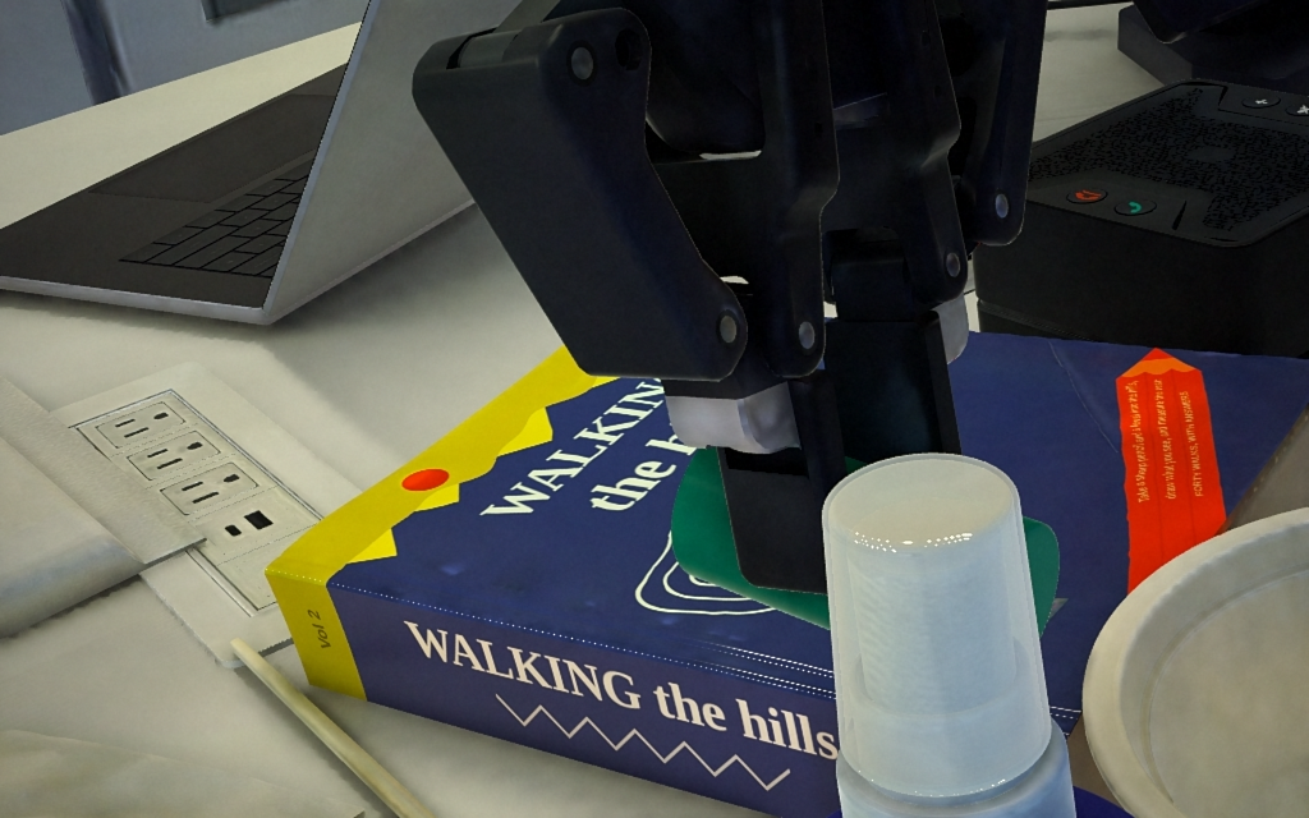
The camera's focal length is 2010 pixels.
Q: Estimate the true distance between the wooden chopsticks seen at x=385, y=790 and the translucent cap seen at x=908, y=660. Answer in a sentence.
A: As the crow flies, the wooden chopsticks seen at x=385, y=790 to the translucent cap seen at x=908, y=660 is 32.1 cm.
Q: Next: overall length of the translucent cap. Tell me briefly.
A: End to end, the translucent cap spans about 3.8 cm.
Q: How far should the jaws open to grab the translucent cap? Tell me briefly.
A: Edge to edge, the translucent cap spans 2.3 cm.
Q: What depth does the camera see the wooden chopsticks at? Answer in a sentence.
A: The wooden chopsticks lie at roughly 51.5 cm from the camera.
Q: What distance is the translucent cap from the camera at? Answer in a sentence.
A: The camera is separated from the translucent cap by 21.7 cm.
